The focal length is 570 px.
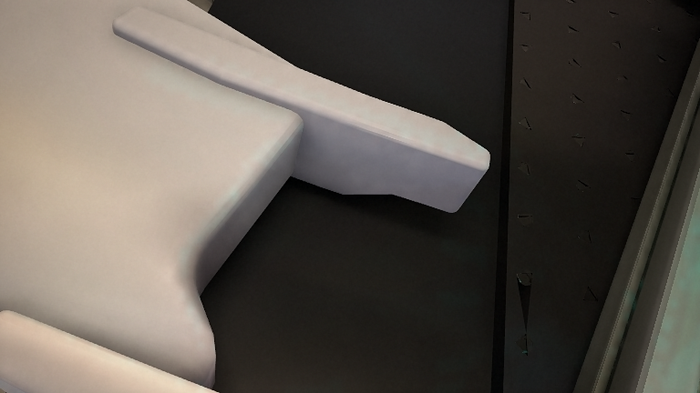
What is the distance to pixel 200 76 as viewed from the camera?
18.1 centimetres

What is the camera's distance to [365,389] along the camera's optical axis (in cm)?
18.0

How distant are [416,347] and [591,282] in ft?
0.24

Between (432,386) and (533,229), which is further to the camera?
(533,229)

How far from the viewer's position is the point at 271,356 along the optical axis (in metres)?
0.18

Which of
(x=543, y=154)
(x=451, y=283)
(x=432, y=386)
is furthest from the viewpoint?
(x=543, y=154)

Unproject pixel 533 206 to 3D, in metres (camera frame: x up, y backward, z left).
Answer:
(-0.004, -0.224, -0.072)

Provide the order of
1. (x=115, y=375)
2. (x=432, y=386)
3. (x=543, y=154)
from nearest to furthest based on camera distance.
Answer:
(x=115, y=375) < (x=432, y=386) < (x=543, y=154)

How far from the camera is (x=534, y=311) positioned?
199mm

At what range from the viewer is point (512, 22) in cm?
28.8

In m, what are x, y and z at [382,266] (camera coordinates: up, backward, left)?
(-0.025, -0.204, -0.012)

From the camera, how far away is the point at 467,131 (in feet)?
0.81

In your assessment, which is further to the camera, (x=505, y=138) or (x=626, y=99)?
(x=626, y=99)

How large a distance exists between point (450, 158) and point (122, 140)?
9.9 cm

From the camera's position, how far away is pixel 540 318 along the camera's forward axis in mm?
198

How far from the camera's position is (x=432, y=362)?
18.9 centimetres

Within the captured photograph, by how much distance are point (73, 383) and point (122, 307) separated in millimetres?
21

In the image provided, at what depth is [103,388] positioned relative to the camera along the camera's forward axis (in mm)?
123

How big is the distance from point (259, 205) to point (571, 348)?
11.7 cm

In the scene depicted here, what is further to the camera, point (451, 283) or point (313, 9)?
point (313, 9)

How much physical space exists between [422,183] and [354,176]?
24mm

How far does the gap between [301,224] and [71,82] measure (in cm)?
8.7

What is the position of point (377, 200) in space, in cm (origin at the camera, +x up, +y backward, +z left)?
(-0.2, -21.8, -1.1)
